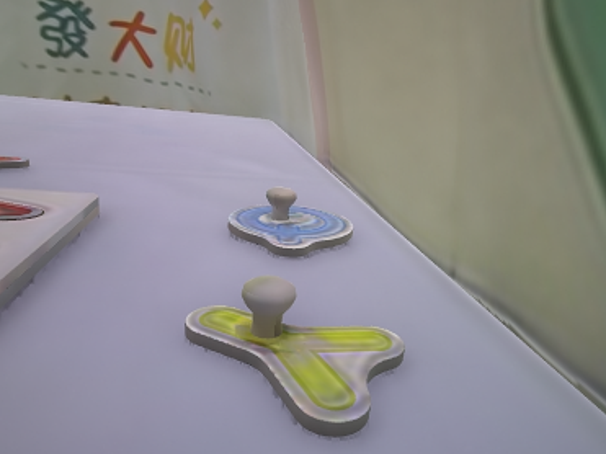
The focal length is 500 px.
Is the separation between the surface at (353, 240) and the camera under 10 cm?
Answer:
No
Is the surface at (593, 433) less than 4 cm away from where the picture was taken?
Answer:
No
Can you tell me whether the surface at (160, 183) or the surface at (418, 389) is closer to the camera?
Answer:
The surface at (418, 389)
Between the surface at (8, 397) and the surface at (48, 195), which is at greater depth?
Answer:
The surface at (48, 195)
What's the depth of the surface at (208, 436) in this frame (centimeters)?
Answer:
About 7.8 cm
